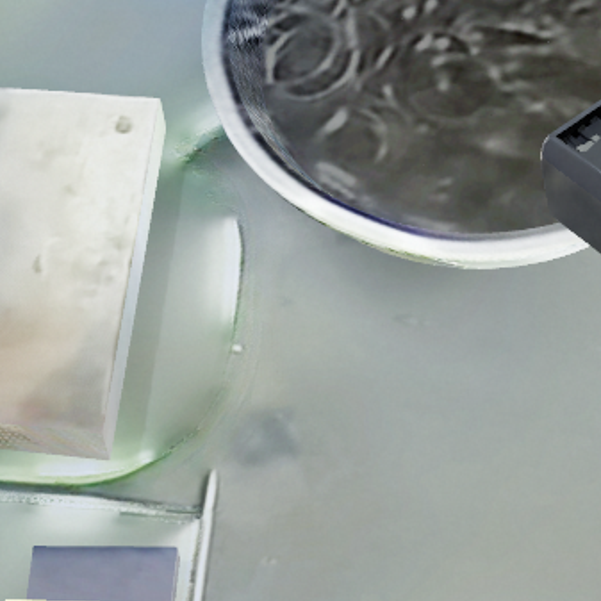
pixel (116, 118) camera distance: 95 cm
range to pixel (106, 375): 89 cm
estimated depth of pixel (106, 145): 94 cm
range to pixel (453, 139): 91 cm
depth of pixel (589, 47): 92 cm
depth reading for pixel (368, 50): 93 cm
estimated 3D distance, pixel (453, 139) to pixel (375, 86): 4 cm
